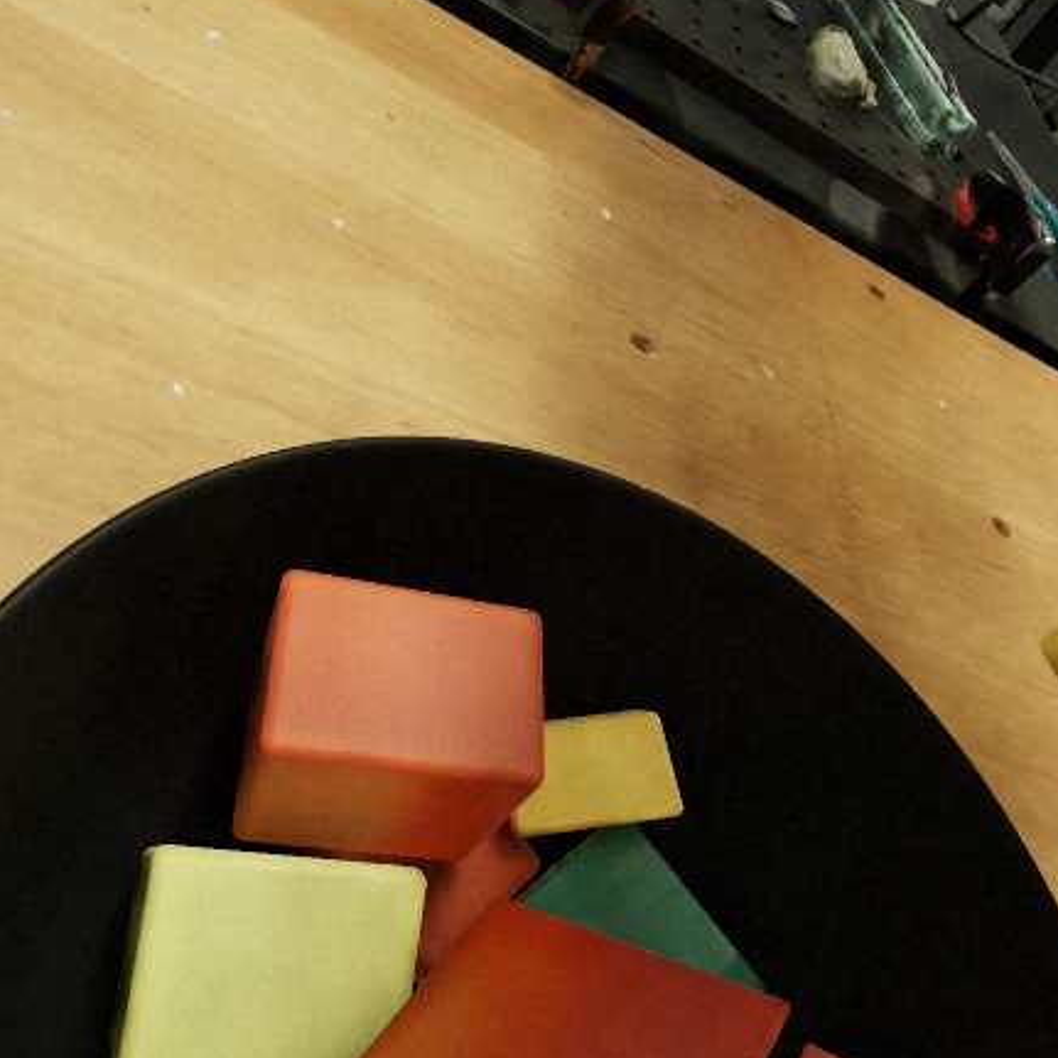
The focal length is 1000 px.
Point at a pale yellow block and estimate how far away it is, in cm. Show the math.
Position in the image: (244, 953)
Endpoints: (122, 965), (411, 991)
Span in the image = √((411 − 122)² + (991 − 965)²) = 290 px
True span ≈ 3.6 cm
Depth = focal length × true span ÷ span in the image = 1000 × 3.6 ÷ 290 = 12.4 cm
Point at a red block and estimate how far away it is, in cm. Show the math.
Position in the image: (396, 695)
Endpoints: (250, 702), (544, 746)
Span in the image = √((544 − 250)² + (746 − 702)²) = 297 px
True span ≈ 4.1 cm
Depth = focal length × true span ÷ span in the image = 1000 × 4.1 ÷ 297 = 13.8 cm
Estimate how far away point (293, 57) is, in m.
0.323
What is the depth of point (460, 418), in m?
0.264
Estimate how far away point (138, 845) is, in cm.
15.2
